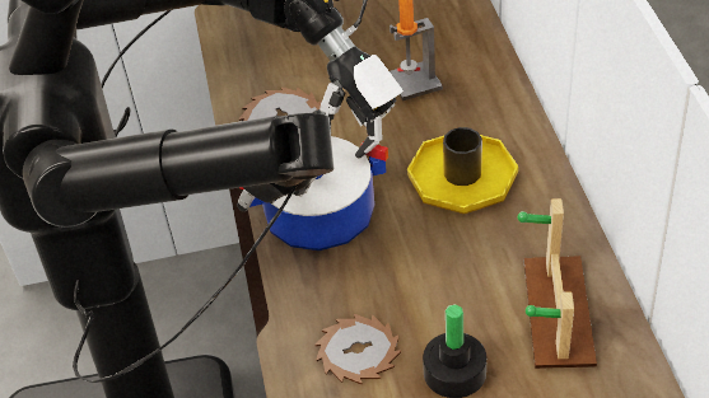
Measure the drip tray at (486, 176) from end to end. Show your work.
Actual span: about 14.0 cm
Endpoints: (446, 209), (478, 132)
Apparent span = sqrt((478 - 446)^2 + (209 - 132)^2) = 83 px
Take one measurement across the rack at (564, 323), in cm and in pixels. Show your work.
Actual span: about 9.1 cm
Endpoints: (527, 290), (584, 281)
Apparent span = sqrt((584 - 527)^2 + (290 - 281)^2) = 58 px
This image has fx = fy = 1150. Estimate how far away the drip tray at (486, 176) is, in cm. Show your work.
Depth = focal length * actual span / apparent span = 1150 * 14.0 / 83 = 194.0 cm
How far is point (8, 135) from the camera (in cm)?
150.8
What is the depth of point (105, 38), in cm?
239.2
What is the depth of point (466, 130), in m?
1.948
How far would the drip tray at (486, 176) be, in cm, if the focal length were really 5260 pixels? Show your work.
Depth = focal length * actual span / apparent span = 5260 * 14.0 / 83 = 887.2 cm
